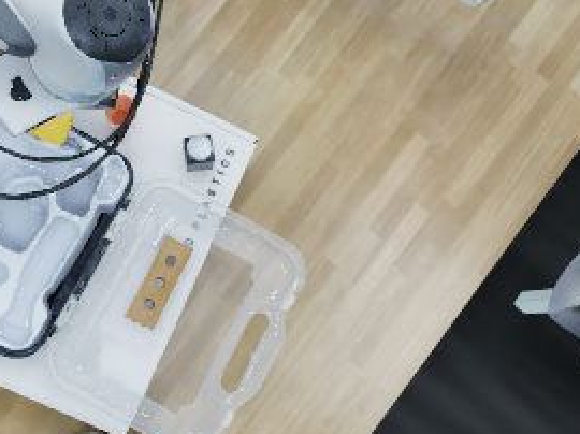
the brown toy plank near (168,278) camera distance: 1.07 m
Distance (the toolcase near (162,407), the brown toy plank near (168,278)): 0.16 m
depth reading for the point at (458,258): 1.28 m
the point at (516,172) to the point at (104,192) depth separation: 0.28 m
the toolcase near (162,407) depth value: 1.06 m
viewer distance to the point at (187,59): 1.24 m
